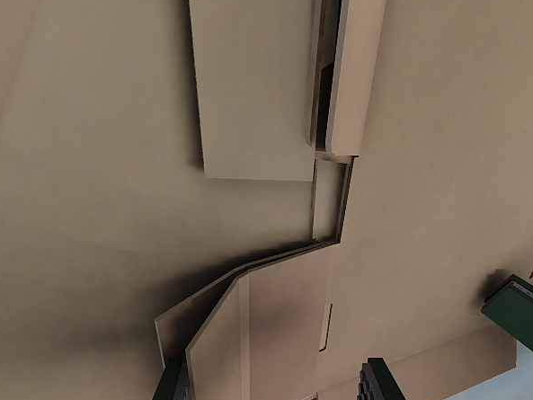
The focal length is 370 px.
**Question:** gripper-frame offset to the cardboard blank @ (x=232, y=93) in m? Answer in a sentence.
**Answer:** Travel 0.013 m to the left, 0.094 m up and 0.005 m forward.

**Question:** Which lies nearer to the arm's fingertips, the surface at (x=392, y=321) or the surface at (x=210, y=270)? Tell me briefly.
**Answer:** The nearer one: the surface at (x=210, y=270).

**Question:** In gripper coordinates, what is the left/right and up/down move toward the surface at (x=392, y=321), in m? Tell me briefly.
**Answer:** Move 0.064 m to the right and 0.020 m down.

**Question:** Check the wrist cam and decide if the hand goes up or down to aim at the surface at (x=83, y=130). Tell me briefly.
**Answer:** Nudge it up.

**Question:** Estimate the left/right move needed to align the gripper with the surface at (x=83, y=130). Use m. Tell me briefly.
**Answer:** Maybe 0.054 m to the left.

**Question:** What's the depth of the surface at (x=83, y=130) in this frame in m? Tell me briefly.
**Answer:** Estimated at 0.101 m.

